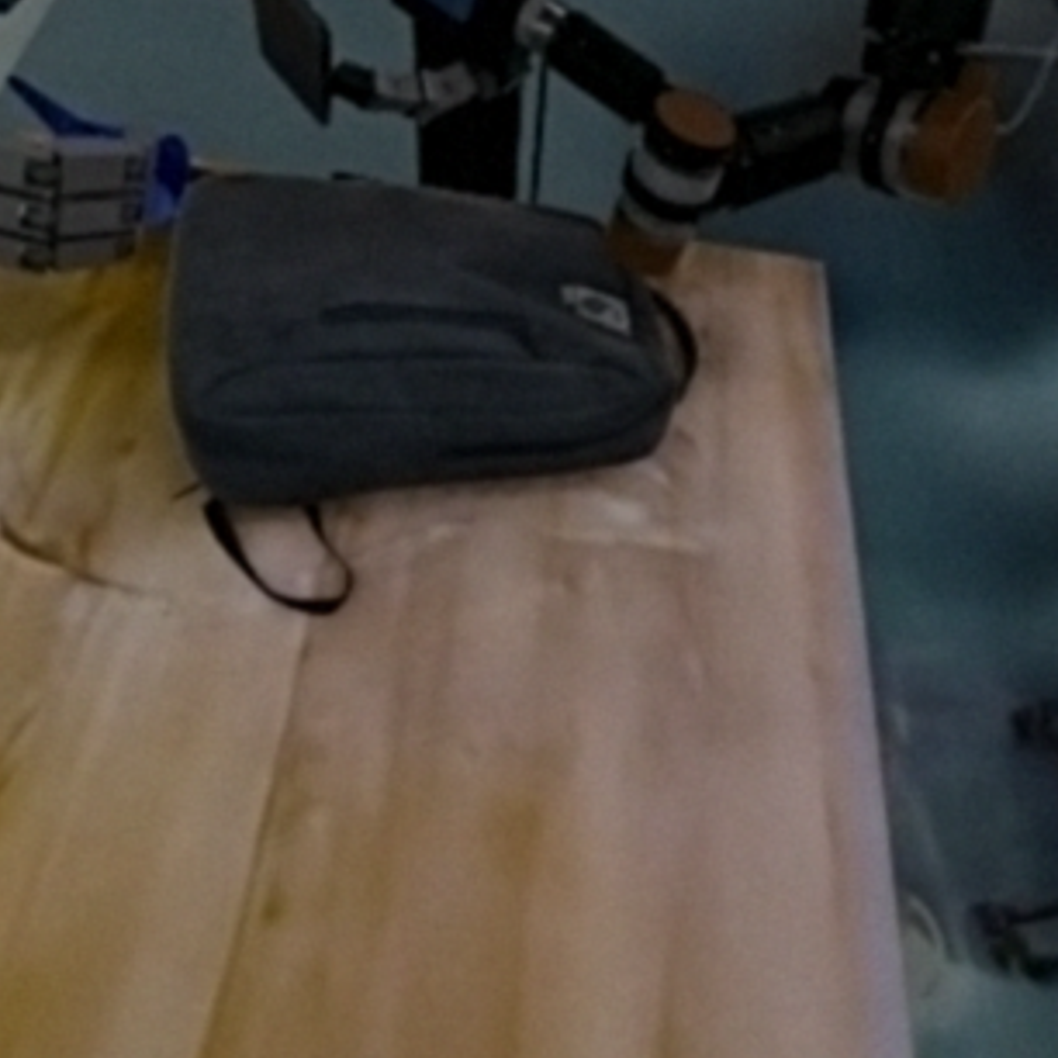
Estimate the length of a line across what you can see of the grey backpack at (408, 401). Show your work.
Physical span ~ 41.2 cm
Edge pixels: (166, 383), (670, 422)
Apparent span = sqrt((670 - 166)**2 + (422 - 383)**2) = 506 px
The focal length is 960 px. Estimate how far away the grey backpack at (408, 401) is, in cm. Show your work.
Distance = focal length * physical span / apparent span = 960 * 41.2 / 506 = 78.2 cm
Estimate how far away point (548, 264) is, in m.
0.900
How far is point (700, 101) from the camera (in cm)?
74.4
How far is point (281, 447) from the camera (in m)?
0.754
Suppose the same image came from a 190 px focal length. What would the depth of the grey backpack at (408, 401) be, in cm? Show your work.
Distance = focal length * physical span / apparent span = 190 * 41.2 / 506 = 15.5 cm
